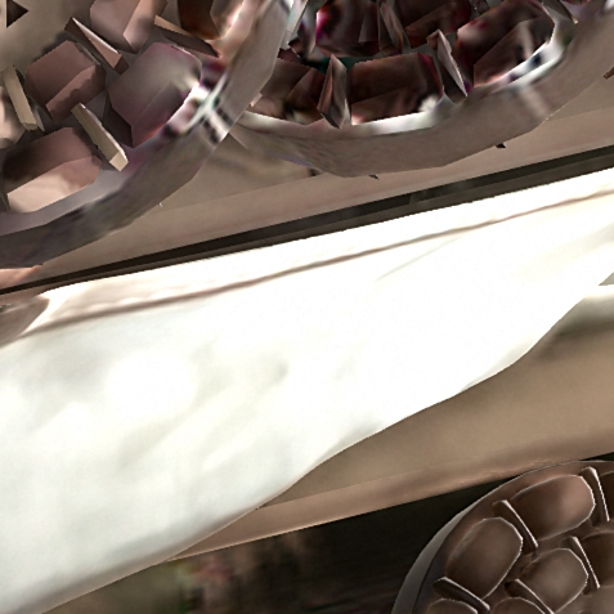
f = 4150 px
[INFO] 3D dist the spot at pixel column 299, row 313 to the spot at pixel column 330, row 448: 7.0 centimeters.
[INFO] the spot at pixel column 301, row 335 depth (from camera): 96.1 centimeters.
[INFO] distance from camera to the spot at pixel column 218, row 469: 97.1 centimeters.
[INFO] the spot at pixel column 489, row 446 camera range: 102.4 centimeters.
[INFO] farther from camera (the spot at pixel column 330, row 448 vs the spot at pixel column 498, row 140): The spot at pixel column 330, row 448.
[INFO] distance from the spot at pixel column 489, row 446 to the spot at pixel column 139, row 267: 15.0 centimeters.
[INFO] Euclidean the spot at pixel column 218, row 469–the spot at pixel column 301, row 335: 3.8 centimeters.
